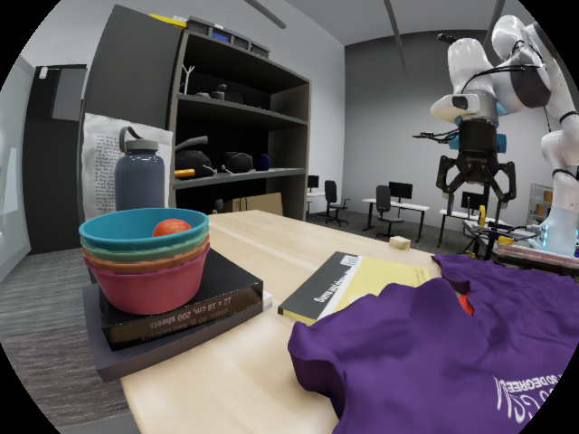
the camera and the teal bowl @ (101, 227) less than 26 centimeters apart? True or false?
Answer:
True.
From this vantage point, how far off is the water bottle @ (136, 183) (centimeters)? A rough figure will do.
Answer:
25 centimeters.
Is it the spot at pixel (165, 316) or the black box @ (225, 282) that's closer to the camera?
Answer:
The spot at pixel (165, 316).
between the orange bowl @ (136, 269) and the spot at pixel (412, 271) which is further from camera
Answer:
The spot at pixel (412, 271).
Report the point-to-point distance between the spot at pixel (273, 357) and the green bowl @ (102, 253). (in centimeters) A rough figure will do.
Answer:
16 centimeters.
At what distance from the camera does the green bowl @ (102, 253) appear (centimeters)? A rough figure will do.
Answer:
10 centimeters.
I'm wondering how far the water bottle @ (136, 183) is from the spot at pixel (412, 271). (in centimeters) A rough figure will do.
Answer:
46 centimeters.
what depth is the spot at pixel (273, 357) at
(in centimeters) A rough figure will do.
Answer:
16 centimeters.
